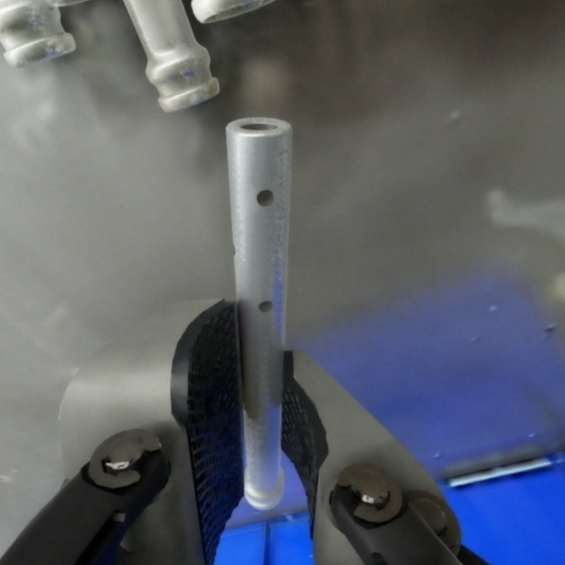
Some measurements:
(1) Depth of the surface at (x=517, y=441) from the viewer?
a. 37.5 cm b. 71.6 cm c. 19.7 cm d. 10.3 cm
Solution: c.
(2) Checking: how far is the silver rod at (x=262, y=233) from my camera right now?
a. 11.2 cm b. 6.8 cm
Solution: b.
(3) For my depth test, please say which of the surface at (x=414, y=279) and the surface at (x=481, y=3) is the farther object.
a. the surface at (x=481, y=3) b. the surface at (x=414, y=279)
Solution: b.
